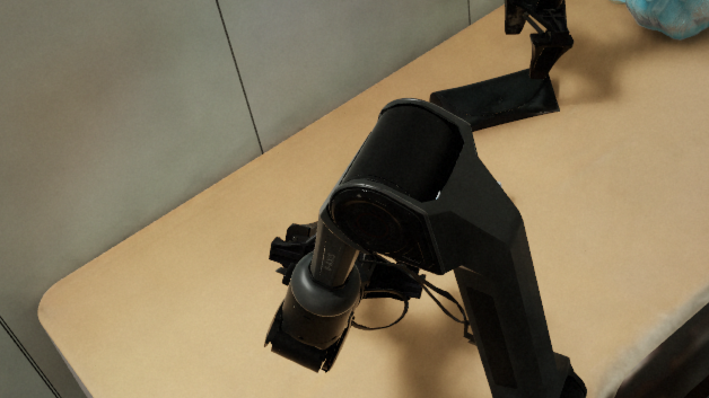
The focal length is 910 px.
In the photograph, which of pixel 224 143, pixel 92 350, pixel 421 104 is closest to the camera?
pixel 421 104

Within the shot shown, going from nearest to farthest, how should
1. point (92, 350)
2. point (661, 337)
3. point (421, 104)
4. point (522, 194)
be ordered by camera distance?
point (421, 104)
point (661, 337)
point (92, 350)
point (522, 194)

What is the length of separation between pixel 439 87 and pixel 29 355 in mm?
700

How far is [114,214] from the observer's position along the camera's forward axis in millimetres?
1209

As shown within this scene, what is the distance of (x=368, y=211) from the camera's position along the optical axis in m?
0.577

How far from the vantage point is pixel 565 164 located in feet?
3.995

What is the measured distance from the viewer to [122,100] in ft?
3.708

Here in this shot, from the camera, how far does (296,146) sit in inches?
51.81

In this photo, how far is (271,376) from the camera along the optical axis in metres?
1.040

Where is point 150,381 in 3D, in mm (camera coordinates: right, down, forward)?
(-238, 214, 1057)

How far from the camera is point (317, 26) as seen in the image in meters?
1.272

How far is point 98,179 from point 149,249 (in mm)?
116

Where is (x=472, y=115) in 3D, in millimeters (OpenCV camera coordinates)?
(165, -117, 1280)

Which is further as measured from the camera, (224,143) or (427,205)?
(224,143)

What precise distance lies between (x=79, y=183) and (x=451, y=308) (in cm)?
49.2

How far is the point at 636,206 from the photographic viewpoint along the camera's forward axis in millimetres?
1148

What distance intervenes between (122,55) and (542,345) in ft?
2.152

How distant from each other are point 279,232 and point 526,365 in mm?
571

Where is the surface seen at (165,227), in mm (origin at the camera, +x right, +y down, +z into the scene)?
(-258, 38, 1234)

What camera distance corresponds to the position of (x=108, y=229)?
47.84 inches

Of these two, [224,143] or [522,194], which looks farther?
[224,143]

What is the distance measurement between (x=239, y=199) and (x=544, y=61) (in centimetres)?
45.1

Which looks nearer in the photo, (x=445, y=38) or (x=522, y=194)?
(x=522, y=194)
